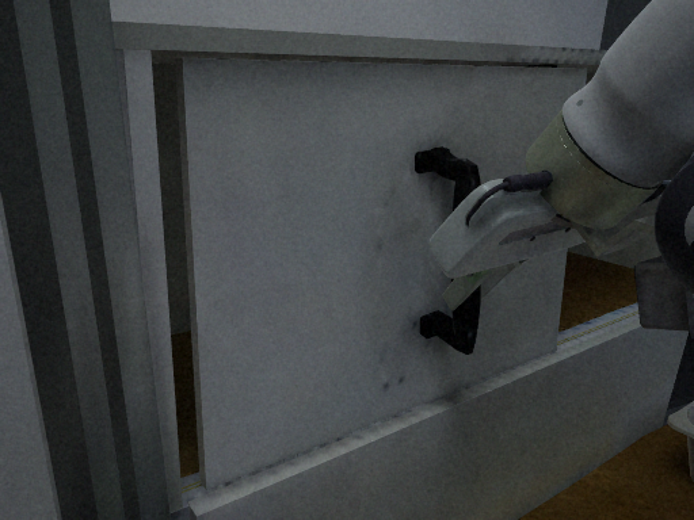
Quick sanity check: the spot at pixel (121, 133) more than 160 mm out from the camera? Reply YES or NO. YES
depth from camera for the spot at pixel (400, 194) 573 mm
Tell me the depth offset from the spot at pixel (106, 416) to the spot at pixel (365, 149). 115 mm
